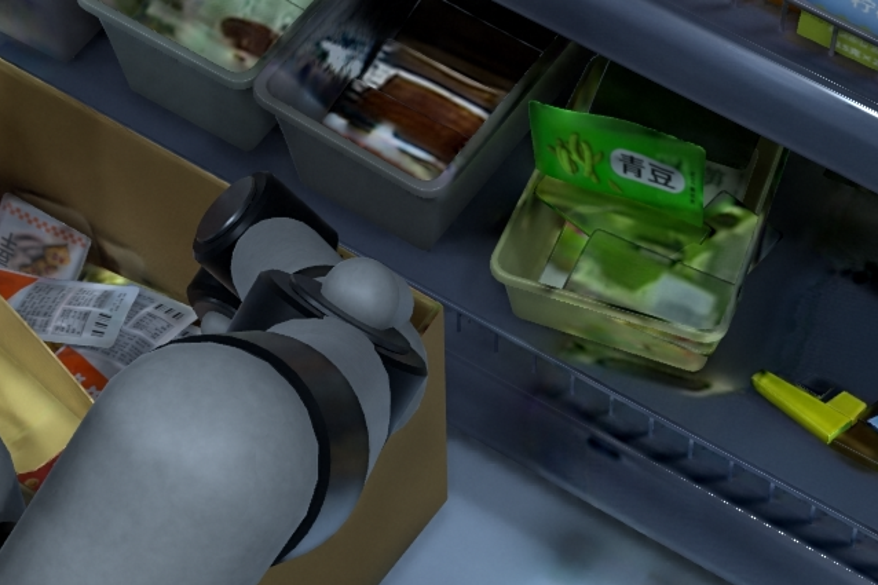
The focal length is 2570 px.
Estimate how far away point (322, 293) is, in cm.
114.5
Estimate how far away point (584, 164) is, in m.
1.731
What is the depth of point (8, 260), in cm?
171.2
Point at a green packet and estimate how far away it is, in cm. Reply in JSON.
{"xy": [670, 183], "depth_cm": 171.2}
